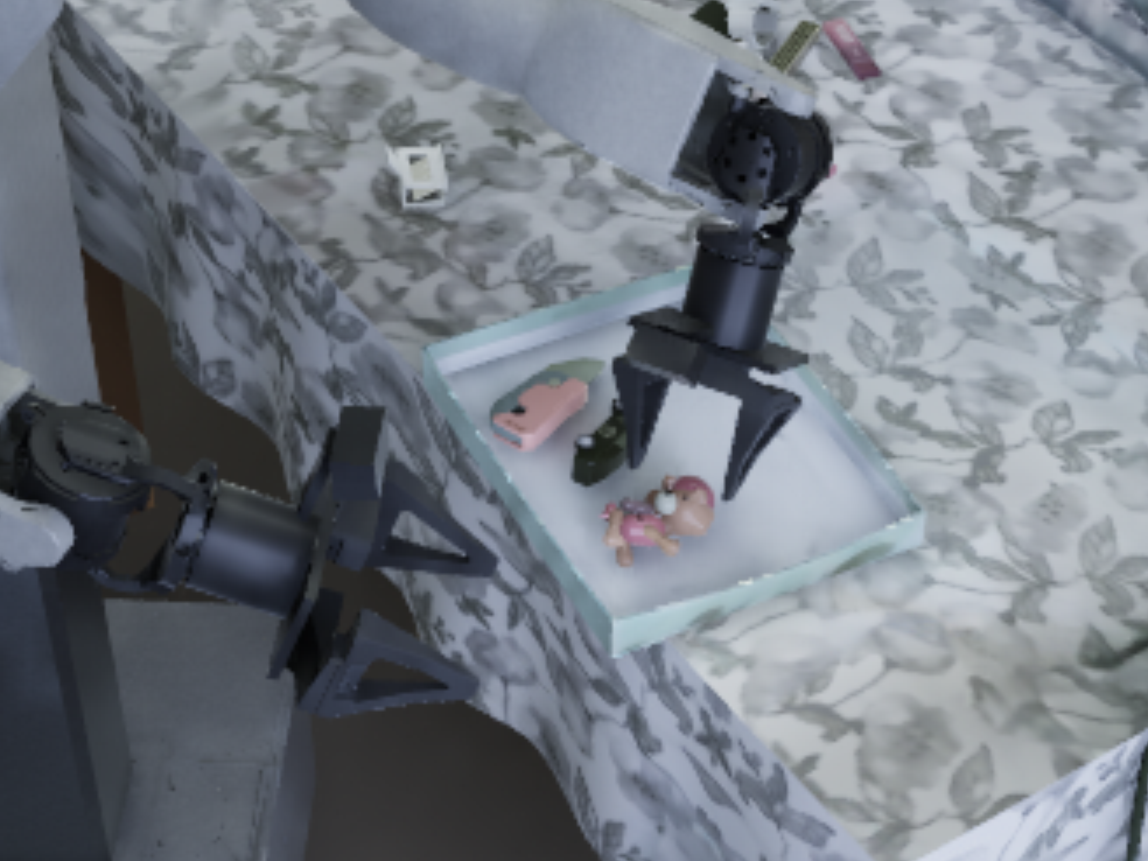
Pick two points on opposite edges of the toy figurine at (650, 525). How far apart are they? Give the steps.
True span ≈ 7.8 cm
Opposite edges: (607, 545), (713, 496)
Span in pixels = √((713 − 607)² + (545 − 496)²) = 117 px
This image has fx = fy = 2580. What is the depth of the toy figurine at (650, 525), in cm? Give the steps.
Distance from the camera = focal length × true span ÷ span in pixels = 2580 × 7.8 ÷ 117 = 172.0 cm
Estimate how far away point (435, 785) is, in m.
2.506
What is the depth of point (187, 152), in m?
2.029
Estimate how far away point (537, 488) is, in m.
1.731
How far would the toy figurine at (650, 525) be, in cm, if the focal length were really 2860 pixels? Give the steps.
Distance from the camera = focal length × true span ÷ span in pixels = 2860 × 7.8 ÷ 117 = 190.7 cm
